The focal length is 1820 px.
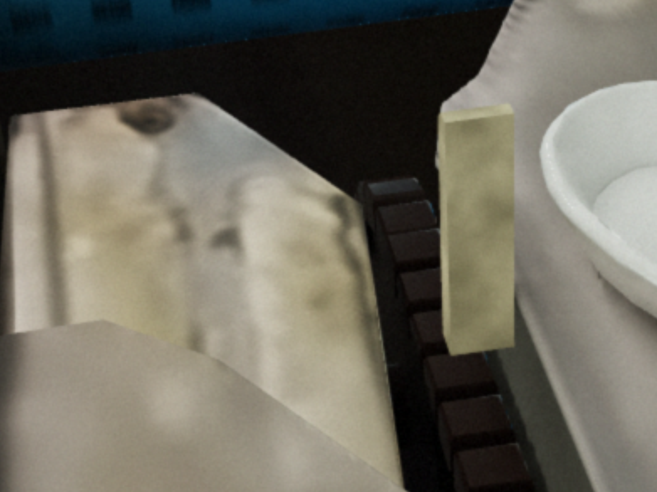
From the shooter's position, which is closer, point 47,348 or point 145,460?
point 145,460

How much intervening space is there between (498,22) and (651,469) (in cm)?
186.7

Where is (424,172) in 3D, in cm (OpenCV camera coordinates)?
(9.7, -7.5, 184.6)

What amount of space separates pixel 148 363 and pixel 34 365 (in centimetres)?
1.8

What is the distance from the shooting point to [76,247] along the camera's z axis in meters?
0.329

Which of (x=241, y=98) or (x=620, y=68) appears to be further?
(x=241, y=98)

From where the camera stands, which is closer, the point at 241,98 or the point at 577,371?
the point at 577,371

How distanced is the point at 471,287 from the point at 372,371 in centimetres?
2.2

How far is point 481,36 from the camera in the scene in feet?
6.795

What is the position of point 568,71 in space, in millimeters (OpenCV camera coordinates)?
(46, -33, 347)

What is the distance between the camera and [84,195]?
34.3 cm

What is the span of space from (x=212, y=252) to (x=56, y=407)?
0.180 ft

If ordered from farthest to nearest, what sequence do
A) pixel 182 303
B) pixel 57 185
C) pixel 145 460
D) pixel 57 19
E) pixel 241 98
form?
pixel 241 98 > pixel 57 19 > pixel 57 185 > pixel 182 303 > pixel 145 460

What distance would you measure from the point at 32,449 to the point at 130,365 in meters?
0.023

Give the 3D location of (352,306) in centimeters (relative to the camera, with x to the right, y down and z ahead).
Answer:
(0.4, 1.0, 31.0)

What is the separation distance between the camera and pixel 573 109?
1.009ft

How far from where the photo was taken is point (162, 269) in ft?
1.056

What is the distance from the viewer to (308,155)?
1885mm

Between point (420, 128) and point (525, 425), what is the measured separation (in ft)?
5.267

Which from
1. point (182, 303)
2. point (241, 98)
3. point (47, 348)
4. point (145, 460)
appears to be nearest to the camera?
point (145, 460)

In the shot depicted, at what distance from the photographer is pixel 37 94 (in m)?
2.023

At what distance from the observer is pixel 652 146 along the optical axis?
311mm

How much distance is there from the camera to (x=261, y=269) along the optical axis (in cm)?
32.0
